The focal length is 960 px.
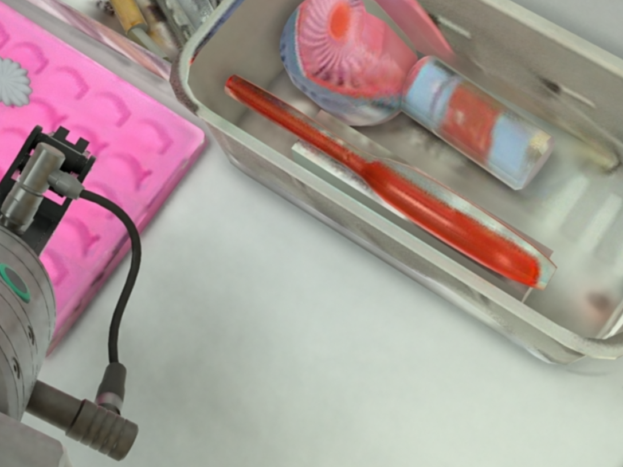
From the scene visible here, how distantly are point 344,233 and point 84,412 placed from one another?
26.4cm

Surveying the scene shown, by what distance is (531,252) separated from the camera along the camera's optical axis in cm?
42.8

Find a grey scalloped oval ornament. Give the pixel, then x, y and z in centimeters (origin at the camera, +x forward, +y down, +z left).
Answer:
(11,86), at (54.1, -8.3, 16.9)

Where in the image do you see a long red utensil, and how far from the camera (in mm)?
[435, 198], 441 mm

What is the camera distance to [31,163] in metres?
0.294

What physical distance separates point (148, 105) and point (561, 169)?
0.752 feet

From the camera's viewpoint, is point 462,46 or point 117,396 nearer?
point 117,396

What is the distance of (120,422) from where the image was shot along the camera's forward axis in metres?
0.258

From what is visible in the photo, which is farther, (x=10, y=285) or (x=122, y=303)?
(x=122, y=303)

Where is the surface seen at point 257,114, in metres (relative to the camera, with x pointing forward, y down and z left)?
(0.535, -0.067, 0.030)

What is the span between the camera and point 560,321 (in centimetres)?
48.3

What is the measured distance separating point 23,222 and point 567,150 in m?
0.316

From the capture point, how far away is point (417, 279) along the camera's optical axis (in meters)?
0.490

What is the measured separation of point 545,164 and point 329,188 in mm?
141

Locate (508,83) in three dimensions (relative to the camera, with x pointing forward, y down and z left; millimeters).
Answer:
(511, -80, -105)

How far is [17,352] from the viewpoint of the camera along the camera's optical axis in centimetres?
22.2

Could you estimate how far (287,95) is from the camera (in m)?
0.537

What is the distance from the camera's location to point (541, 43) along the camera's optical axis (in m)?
0.464

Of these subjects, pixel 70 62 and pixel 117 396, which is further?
pixel 70 62
